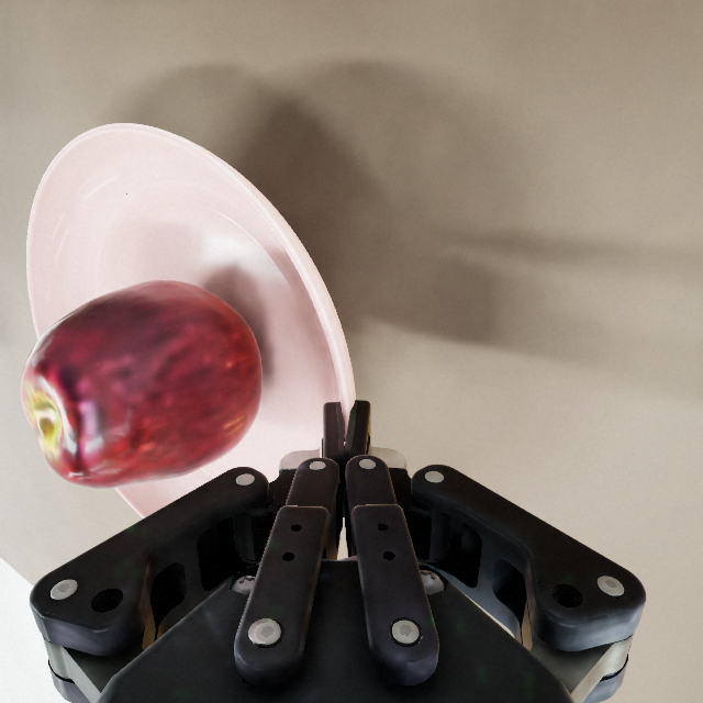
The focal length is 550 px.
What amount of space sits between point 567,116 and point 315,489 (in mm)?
141

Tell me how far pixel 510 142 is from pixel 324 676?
0.170 m

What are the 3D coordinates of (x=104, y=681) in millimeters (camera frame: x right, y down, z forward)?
(-46, 61, 102)

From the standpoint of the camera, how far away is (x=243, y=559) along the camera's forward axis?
149 millimetres

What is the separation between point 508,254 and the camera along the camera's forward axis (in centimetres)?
20.4

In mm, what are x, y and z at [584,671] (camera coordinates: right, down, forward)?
(44, 60, 103)

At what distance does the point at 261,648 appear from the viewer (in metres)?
0.095

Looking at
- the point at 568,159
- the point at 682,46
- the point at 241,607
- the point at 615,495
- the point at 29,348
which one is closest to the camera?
the point at 241,607

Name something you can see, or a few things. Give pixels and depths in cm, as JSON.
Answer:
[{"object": "dark red apple", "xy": [201, 389], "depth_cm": 19.4}]

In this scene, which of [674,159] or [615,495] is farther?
[615,495]

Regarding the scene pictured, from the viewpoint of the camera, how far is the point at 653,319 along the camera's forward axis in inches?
7.24

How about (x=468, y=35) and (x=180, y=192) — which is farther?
(x=180, y=192)

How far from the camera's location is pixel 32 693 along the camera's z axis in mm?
939

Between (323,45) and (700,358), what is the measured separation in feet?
0.589

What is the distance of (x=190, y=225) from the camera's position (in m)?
0.233

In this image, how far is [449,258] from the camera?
0.218 meters

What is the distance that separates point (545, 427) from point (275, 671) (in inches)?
6.19

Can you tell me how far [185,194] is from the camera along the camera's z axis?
22.7 cm
